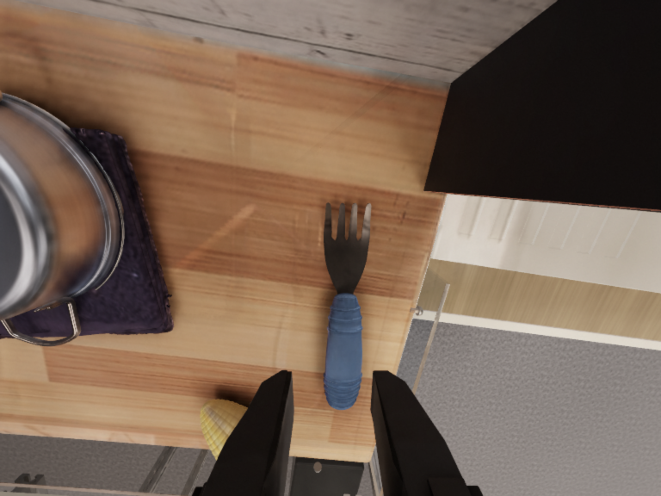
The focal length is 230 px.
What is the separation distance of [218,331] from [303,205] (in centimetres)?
9.2

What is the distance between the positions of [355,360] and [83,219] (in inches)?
5.63

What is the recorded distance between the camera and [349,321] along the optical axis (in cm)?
12.6

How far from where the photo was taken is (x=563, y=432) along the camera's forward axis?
3.292 ft

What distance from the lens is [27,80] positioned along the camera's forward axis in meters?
0.103

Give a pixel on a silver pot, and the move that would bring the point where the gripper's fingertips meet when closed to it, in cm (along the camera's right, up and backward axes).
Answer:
(69, 232), offset (-10.4, 6.8, 0.6)

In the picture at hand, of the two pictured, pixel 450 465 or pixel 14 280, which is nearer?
pixel 450 465

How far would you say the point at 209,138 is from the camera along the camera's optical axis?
11.1 cm

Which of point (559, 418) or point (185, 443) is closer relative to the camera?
point (185, 443)

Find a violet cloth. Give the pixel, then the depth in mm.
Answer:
(121,298), 120 mm

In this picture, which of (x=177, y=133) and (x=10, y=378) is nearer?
(x=177, y=133)

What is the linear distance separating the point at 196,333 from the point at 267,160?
0.110 m

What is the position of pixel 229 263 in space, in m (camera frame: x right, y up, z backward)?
(-0.056, -0.009, -0.129)

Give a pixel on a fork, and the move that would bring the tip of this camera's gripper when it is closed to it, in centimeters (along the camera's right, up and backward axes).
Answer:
(343, 357), offset (0.6, 0.0, -3.3)

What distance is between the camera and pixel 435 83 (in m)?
0.108

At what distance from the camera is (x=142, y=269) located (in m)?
0.117

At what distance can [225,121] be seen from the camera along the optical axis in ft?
0.360

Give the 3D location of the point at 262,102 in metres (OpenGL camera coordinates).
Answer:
(-0.031, 0.068, -0.108)

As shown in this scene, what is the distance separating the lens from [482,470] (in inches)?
41.47

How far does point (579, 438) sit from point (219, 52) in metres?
1.726

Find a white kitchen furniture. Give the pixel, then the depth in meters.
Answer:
[594,338], 0.289 meters
